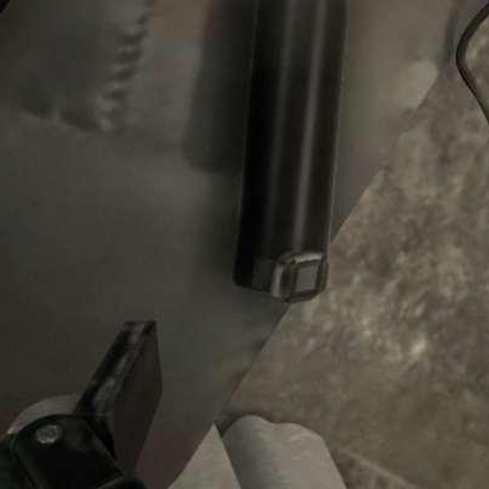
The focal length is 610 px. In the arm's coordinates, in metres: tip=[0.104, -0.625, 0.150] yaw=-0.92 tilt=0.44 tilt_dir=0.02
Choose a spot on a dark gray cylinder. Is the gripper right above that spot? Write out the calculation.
Dark gray cylinder: pixel (292, 164)
Spot straight below the gripper: (268, 293)
Offset right in the image ≈ 0.010 m
Offset up in the image ≈ 0.051 m
Image right, in the arm's axes = (cos(yaw), sin(yaw)) = (cos(-0.92), sin(-0.92)) = (0.606, -0.796)
Image up, in the arm's axes = (-sin(yaw), cos(yaw)) = (0.796, 0.606)
Move = offset right × image right + offset up × image up = 0.010 × (0.606, -0.796) + 0.051 × (0.796, 0.606) = (0.047, 0.023) m
Target = tip + move = (0.104, -0.625) + (0.047, 0.023) = (0.151, -0.602) m
Distance to move = √(0.047² + 0.023²) = 0.052 m
Lined up (within 0.02 m)? 0.052 ≥ 0.02, so no
